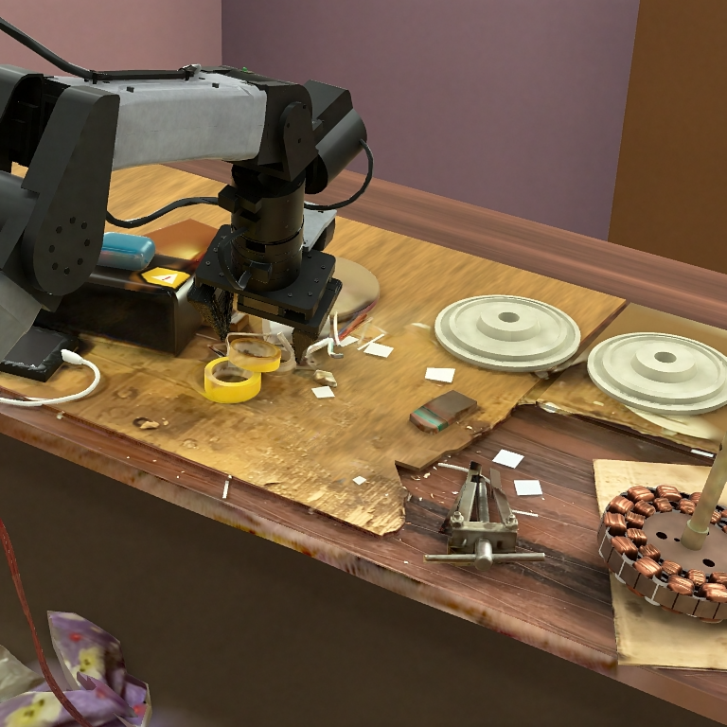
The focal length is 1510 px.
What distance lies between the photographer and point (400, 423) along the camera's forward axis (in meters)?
1.281

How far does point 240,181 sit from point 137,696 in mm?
575

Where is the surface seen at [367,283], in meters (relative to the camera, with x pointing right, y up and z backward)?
(0.004, 0.078, -1.479)

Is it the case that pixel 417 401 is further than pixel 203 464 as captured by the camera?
Yes

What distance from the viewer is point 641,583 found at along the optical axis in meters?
1.065

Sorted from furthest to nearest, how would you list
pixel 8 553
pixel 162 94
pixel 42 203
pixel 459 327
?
1. pixel 459 327
2. pixel 8 553
3. pixel 162 94
4. pixel 42 203

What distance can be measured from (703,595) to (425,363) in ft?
1.296

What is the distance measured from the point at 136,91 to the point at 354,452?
0.394m

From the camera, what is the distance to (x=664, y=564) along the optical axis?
1073 mm

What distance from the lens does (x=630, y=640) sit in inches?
41.73

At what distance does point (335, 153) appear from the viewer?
1187mm

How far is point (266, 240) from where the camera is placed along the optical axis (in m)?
1.174

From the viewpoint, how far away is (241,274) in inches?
47.80

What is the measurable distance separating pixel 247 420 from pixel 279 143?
275 mm

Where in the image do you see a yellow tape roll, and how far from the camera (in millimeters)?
[242,348], 1341 millimeters

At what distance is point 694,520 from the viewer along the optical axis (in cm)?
109.5

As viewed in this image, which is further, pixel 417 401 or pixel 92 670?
pixel 92 670

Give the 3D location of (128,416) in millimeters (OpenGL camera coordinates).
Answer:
(-198, -45, -1273)

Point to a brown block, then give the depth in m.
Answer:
(430, 422), 1.270 m
